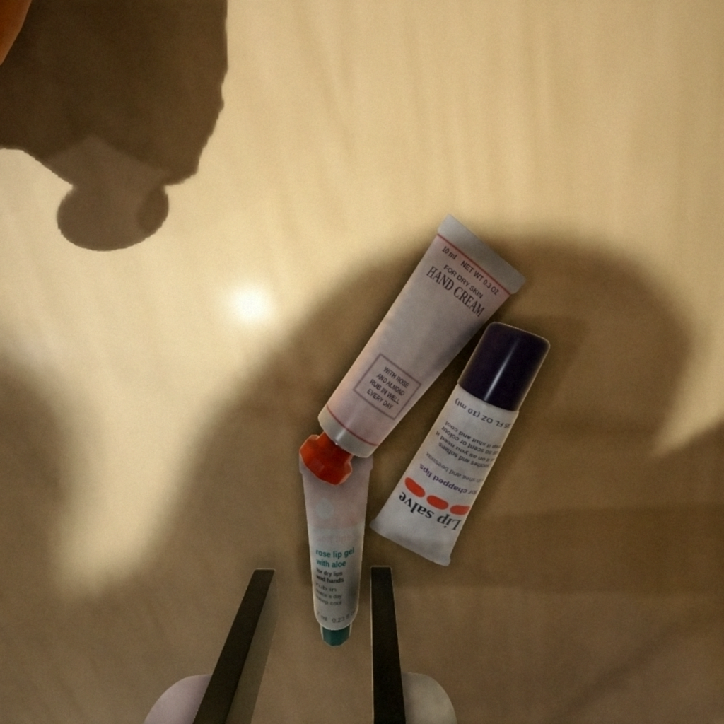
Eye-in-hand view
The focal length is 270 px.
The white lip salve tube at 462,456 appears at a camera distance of 8 cm.
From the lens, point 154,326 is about 9 cm away.
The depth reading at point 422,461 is 8 cm.
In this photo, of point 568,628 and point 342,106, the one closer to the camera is point 342,106.
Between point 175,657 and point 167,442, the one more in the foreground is point 167,442.
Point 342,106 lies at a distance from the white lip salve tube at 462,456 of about 10 cm.
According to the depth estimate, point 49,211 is 8 cm from the camera.
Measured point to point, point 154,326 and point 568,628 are 19 cm apart.
